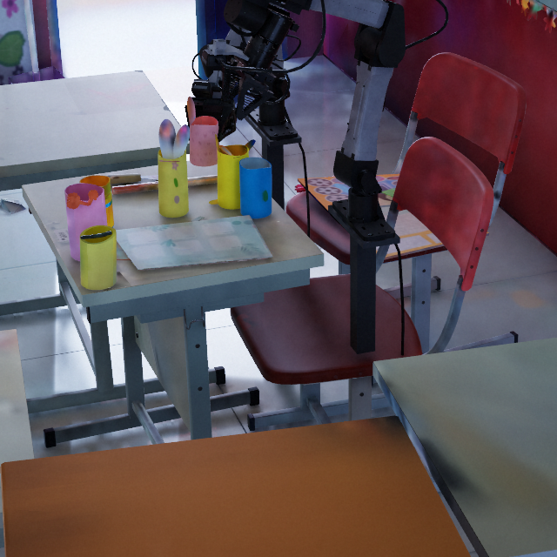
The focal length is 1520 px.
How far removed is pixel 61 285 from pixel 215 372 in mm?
627

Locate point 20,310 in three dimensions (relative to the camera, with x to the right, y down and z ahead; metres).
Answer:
(-0.733, 0.090, 4.319)

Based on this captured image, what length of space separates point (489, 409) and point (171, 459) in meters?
0.550

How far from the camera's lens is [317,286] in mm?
3607

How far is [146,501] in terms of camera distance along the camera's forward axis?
2.194m

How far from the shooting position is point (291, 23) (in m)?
2.862

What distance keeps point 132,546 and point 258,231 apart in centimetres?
114.4

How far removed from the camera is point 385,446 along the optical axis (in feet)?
7.598

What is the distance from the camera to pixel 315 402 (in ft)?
12.176

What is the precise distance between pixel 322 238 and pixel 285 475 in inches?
66.53

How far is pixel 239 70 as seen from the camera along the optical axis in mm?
2861

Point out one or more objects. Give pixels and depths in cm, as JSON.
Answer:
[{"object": "pale rectangular sheet", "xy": [235, 241], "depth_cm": 308.3}, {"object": "small yellow cup", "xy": [99, 267], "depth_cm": 289.3}, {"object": "pale yellow cup", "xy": [167, 180], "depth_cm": 318.6}, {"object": "pink cup", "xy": [198, 137], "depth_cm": 329.4}, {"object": "bright yellow cup", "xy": [227, 199], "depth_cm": 324.6}]

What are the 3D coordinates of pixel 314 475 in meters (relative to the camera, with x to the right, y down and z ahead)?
(0.053, 0.291, 2.246)

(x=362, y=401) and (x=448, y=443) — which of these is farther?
(x=362, y=401)

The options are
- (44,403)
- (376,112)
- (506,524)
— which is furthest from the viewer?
(44,403)

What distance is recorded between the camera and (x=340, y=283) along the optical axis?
3.624 m

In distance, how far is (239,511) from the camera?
2.167 meters

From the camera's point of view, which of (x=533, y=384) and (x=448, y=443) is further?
(x=533, y=384)
